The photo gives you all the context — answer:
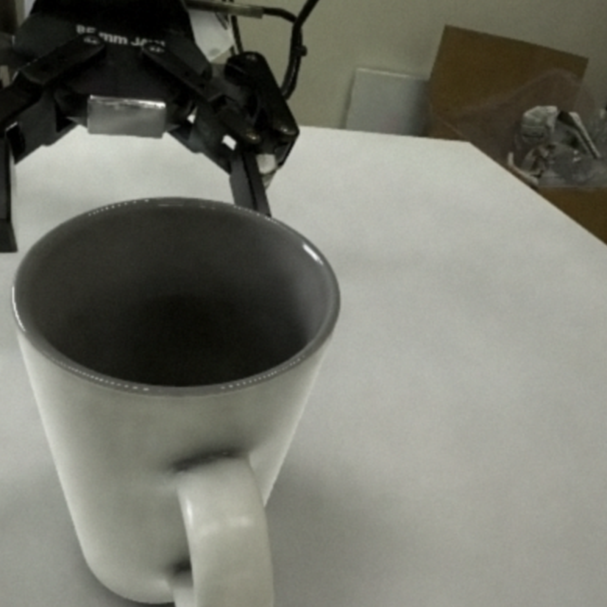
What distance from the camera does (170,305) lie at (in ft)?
0.611

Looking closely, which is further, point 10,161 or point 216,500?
point 10,161

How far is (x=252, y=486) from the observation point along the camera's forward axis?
0.112 metres

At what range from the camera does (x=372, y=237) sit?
42.2cm

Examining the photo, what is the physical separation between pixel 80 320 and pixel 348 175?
1.335ft

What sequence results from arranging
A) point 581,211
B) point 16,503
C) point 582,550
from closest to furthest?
point 16,503 → point 582,550 → point 581,211

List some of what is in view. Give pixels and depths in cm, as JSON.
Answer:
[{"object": "white cup", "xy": [156, 298], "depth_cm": 18.2}]

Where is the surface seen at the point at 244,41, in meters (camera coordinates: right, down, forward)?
(-0.191, -0.857, 1.483)

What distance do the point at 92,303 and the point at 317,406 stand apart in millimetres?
144

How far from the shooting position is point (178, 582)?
6.14 inches

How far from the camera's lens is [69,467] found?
0.442 feet

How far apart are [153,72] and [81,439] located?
0.542 ft

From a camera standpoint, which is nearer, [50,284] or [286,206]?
[50,284]

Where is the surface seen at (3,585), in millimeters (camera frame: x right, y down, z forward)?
(-104, 98, 188)

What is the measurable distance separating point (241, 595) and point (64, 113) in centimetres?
19.4

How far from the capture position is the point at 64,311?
5.85 inches

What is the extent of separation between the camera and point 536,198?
22.58 inches

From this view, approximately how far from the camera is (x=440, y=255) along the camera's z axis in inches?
16.58
